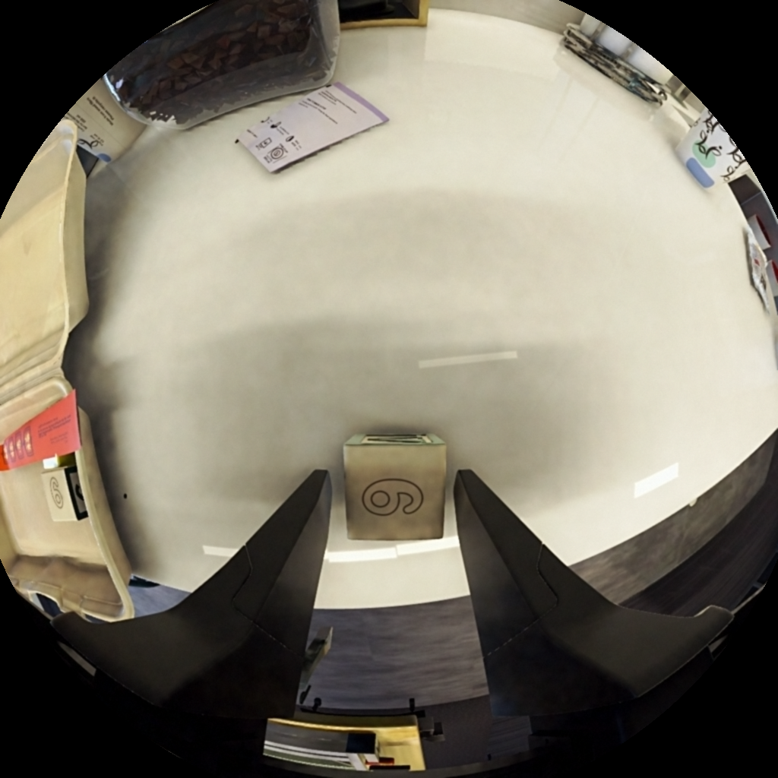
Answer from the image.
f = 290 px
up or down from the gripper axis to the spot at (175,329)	up
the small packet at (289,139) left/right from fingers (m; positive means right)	-0.057
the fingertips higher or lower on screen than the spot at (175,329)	lower
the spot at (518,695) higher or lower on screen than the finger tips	lower
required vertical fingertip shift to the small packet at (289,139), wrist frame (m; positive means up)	0.134
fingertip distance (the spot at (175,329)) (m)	0.124
